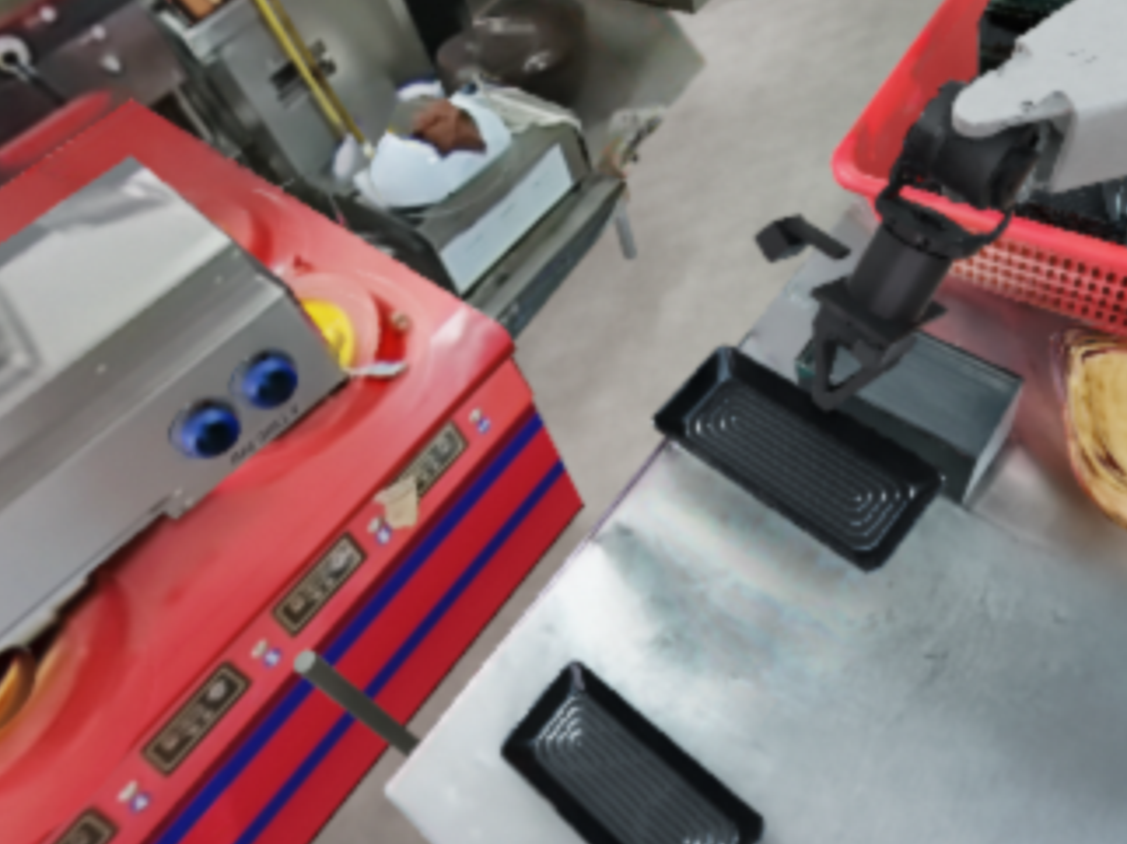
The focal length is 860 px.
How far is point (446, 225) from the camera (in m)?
1.75
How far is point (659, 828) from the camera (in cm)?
67.8
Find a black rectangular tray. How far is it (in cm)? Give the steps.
Position in the image: (866, 492)
Edges: (690, 374), (913, 527)
Span in pixels = √((913 - 690)² + (527 - 374)²) = 270 px
True span ≈ 21.0 cm
Distance from the camera = focal length · true span / span in pixels = 860 · 21.0 / 270 = 66.9 cm
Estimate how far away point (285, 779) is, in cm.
122.9
